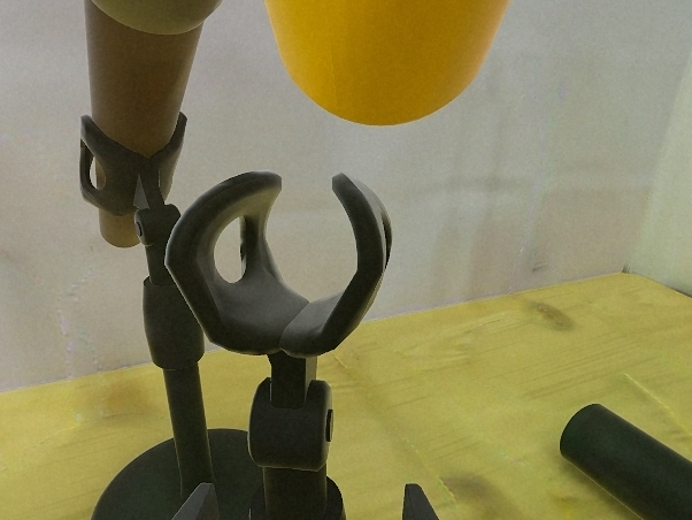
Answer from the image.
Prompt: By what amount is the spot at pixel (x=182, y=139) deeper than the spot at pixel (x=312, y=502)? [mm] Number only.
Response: 102

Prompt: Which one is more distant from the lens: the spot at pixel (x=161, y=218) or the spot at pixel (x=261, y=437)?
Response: spot at pixel (x=161, y=218)

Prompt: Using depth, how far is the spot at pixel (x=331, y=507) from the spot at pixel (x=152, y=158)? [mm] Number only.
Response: 145

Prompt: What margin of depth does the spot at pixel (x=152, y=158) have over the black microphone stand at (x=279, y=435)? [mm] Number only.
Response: 103

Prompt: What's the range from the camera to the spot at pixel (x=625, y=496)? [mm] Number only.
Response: 262

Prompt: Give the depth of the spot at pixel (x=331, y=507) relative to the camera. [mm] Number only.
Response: 104

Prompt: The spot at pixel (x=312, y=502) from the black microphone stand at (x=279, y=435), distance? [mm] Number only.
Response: 19

